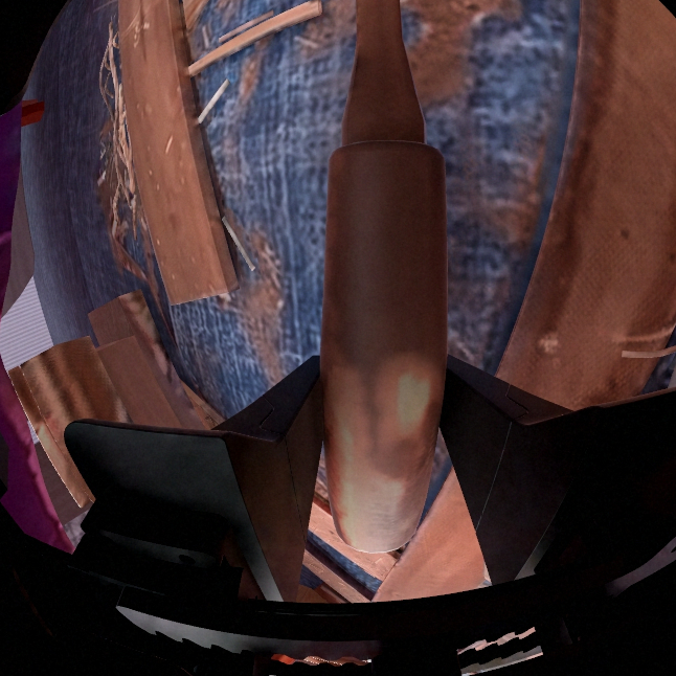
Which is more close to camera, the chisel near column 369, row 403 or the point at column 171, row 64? The chisel near column 369, row 403 sits closer.
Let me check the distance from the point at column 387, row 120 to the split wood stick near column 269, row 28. approx 0.106 m
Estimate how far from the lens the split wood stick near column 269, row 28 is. Maybe 0.108 m.
